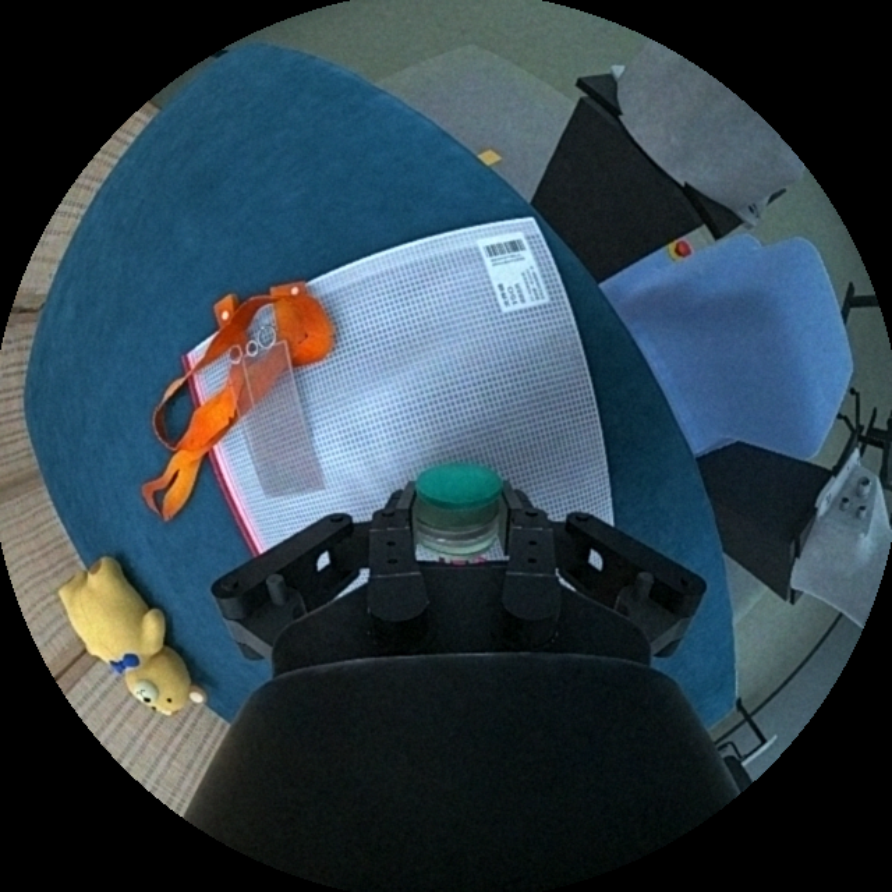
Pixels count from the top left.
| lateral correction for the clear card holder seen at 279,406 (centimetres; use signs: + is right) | -10.1 |
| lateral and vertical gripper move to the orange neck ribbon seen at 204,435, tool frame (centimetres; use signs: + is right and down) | (-16.7, -3.1) |
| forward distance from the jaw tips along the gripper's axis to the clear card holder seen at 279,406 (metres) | 0.017 |
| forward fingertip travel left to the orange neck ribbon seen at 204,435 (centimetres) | 1.8 |
